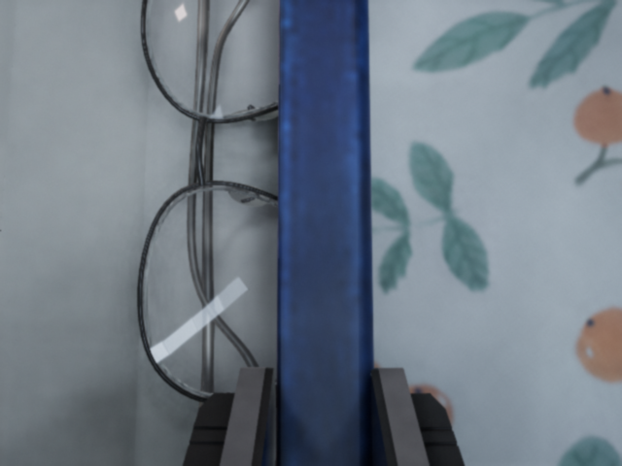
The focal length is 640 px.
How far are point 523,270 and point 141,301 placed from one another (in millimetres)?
139

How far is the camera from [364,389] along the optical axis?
0.12 m

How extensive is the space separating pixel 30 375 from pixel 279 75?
91mm

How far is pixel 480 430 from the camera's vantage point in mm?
215

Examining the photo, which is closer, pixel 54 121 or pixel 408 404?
pixel 408 404

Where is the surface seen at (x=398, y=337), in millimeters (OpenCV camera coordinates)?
(30, 36, 220)

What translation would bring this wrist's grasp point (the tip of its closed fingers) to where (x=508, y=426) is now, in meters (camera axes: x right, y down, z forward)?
(0.064, 0.027, 0.088)

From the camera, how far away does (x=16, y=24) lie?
16.2 cm

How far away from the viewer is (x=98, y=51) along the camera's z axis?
0.17 meters

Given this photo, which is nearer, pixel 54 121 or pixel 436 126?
pixel 54 121

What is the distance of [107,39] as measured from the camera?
0.17 metres

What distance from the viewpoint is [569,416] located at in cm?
21.5

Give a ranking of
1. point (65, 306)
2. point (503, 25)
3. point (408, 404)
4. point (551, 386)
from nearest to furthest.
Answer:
1. point (408, 404)
2. point (65, 306)
3. point (551, 386)
4. point (503, 25)

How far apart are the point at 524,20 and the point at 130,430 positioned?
7.79 inches

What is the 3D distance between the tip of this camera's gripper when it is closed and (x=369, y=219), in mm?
42

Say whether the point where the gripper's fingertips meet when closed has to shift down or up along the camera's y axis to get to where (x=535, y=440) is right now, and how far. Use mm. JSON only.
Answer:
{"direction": "down", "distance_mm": 31}

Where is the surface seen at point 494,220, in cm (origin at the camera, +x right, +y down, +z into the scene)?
(6.5, -0.4, 22.7)

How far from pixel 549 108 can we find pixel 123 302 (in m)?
0.17

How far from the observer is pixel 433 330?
8.67 inches

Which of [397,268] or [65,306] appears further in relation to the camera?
[397,268]

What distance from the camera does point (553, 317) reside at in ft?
0.72

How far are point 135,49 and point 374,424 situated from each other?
0.11m

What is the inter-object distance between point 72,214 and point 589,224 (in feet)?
0.56

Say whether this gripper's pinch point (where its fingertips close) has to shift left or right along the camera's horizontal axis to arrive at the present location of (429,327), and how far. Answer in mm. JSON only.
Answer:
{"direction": "right", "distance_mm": 39}

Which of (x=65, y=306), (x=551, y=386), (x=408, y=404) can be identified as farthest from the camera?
(x=551, y=386)

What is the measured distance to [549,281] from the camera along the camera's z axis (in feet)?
0.73

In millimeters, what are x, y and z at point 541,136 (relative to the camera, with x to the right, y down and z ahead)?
(84, -35, 232)
